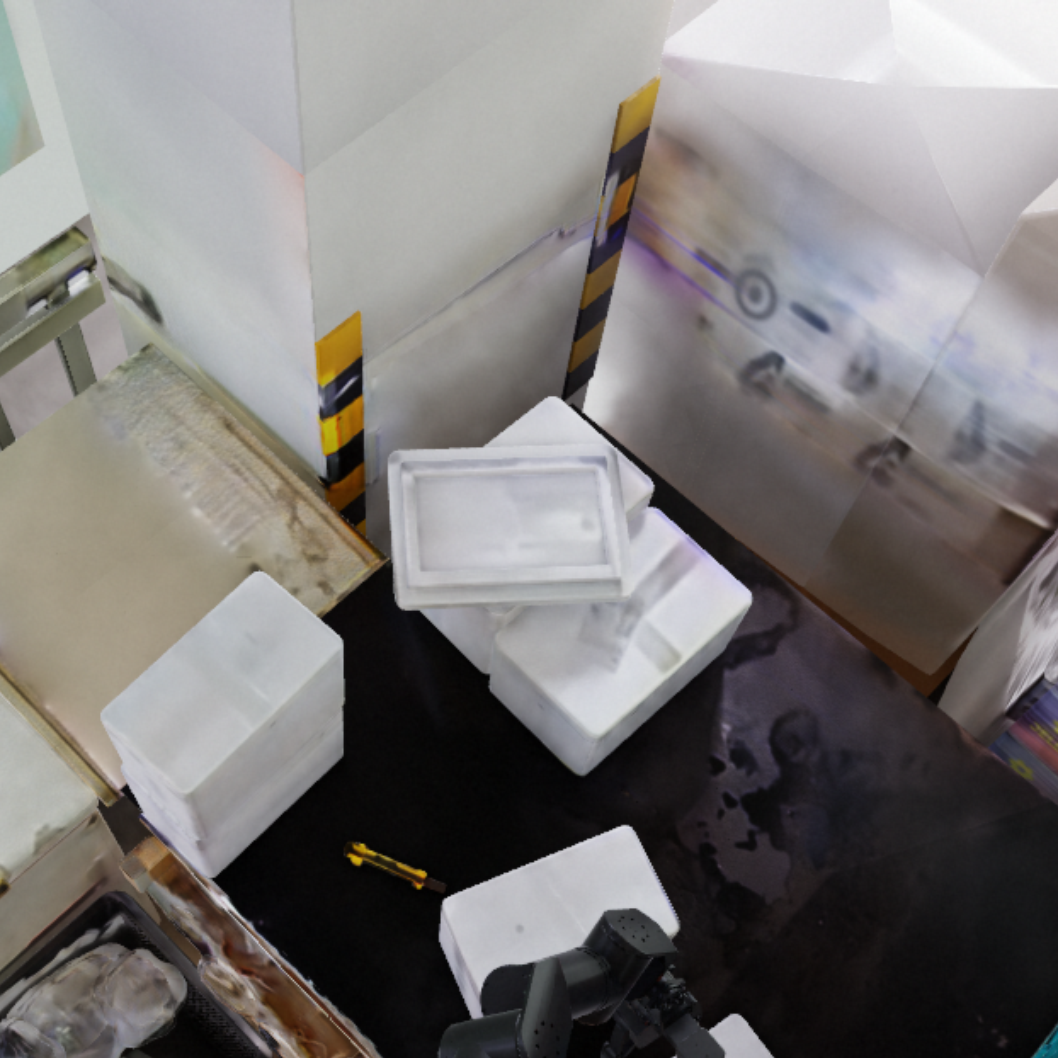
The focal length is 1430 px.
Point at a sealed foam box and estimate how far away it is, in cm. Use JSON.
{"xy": [261, 684], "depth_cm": 179.1}
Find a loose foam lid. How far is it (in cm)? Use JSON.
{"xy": [458, 550], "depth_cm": 205.1}
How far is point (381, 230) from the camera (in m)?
1.966
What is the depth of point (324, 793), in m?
2.148
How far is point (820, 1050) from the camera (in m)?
2.016
